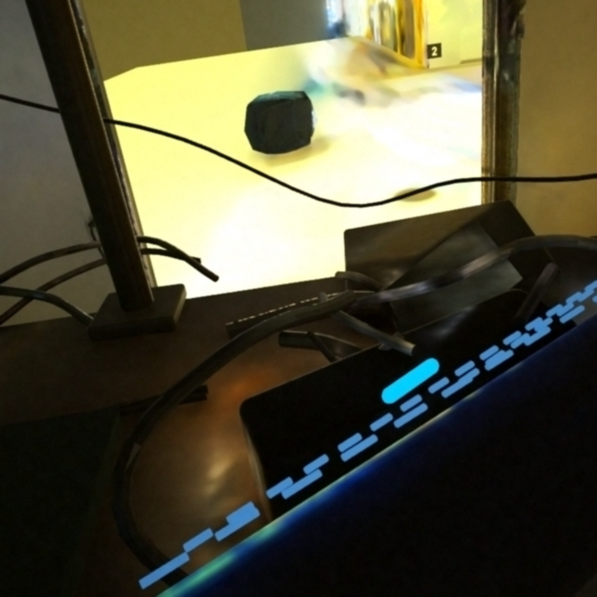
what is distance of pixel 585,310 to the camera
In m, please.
Roughly 0.352m
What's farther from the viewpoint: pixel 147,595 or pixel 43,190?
Pixel 43,190
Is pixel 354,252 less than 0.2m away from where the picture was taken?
No
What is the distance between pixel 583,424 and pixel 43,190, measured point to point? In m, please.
Roughly 1.893m
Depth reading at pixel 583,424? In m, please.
Roughly 0.180m
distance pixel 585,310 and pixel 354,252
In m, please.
Roughly 0.156m
